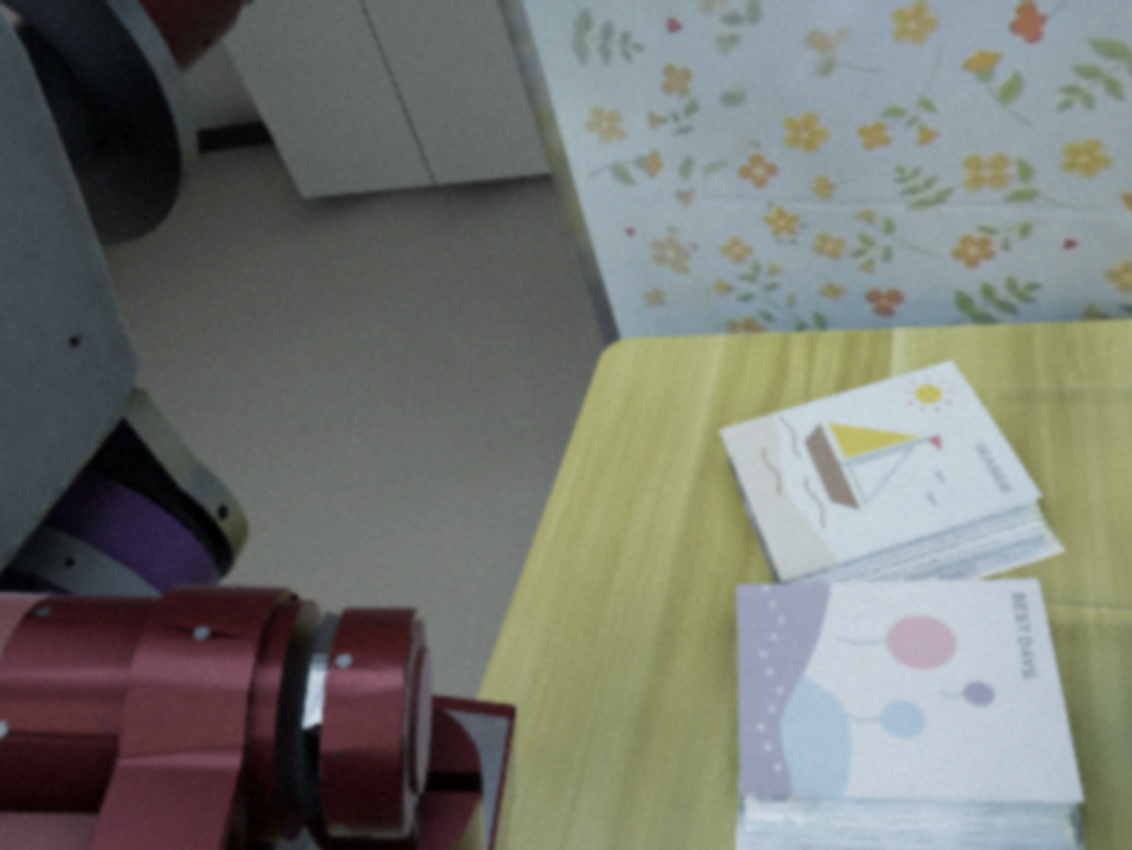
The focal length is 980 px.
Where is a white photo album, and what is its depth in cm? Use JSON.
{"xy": [902, 687], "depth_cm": 55.0}
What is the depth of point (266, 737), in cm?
20.0
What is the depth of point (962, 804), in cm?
51.2
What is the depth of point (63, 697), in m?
0.200
